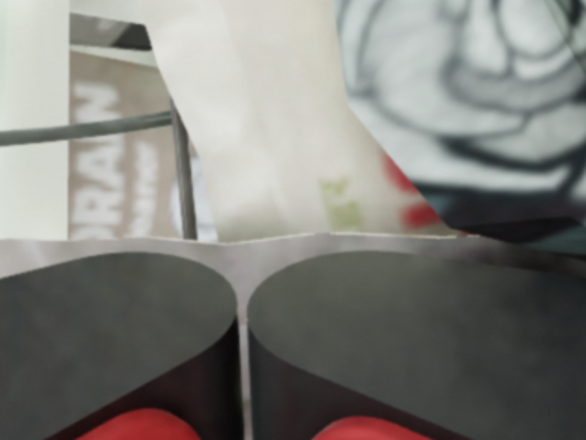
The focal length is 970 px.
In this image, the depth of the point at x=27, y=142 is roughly 15.6cm.
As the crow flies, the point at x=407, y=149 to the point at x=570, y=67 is 1.9cm.
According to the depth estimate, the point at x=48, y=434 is 7.9cm from the camera.
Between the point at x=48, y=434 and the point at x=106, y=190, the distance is 30.9cm.
